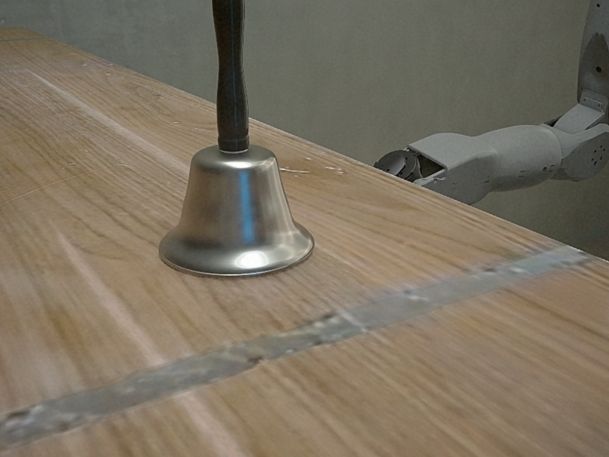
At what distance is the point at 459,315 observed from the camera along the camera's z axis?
28.9cm

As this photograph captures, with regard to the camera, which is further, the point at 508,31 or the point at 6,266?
the point at 508,31

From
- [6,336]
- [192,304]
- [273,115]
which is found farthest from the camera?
[273,115]

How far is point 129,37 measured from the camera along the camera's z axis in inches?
58.10

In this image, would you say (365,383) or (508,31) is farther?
(508,31)

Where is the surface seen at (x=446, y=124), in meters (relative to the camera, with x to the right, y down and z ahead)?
(0.414, -0.302, 2.044)

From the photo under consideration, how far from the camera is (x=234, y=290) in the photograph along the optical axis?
0.31m

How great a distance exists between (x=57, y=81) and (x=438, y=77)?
1.37 metres

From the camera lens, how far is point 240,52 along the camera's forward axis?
0.32 metres

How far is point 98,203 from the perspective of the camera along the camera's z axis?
0.42 meters

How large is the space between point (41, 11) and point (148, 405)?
4.316ft

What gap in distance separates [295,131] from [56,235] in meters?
1.42

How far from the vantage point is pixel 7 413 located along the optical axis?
9.01 inches

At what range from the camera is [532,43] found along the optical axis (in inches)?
84.15

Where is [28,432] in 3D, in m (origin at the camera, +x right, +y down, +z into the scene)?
(-0.085, 0.063, 0.220)

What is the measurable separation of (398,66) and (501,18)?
39.6 centimetres

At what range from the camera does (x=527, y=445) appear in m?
0.21
